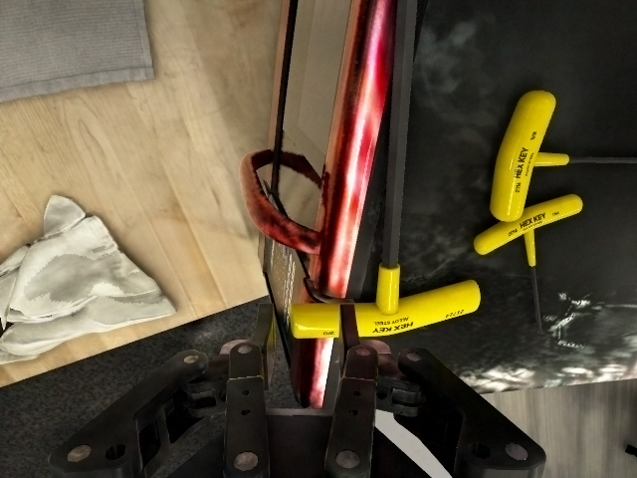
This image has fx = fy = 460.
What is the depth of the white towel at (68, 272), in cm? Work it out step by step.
True span ≈ 15.7 cm
Opposite edges: (47, 205), (87, 333)
Span in the image = √((87 - 47)² + (333 - 205)²) = 134 px
Depth = focal length × true span / span in the image = 460 × 15.7 / 134 = 53.9 cm
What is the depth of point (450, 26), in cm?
25.0
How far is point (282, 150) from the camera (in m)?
0.461
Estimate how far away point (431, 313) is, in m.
0.311
